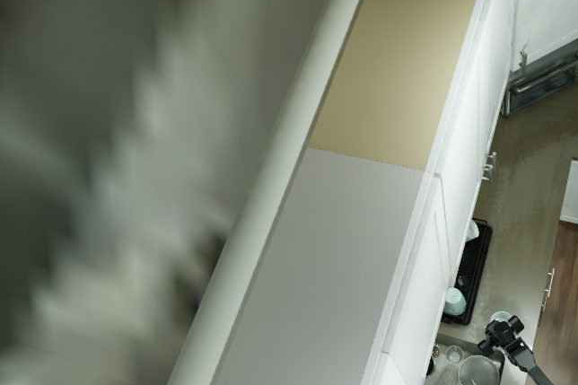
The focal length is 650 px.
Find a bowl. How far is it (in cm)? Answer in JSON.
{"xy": [477, 378], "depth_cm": 268.1}
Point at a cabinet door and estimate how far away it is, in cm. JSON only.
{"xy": [405, 335], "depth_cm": 153.0}
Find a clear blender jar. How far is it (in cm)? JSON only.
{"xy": [447, 376], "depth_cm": 267.1}
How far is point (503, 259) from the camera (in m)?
2.748
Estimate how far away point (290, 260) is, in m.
1.466
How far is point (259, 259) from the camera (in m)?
1.497
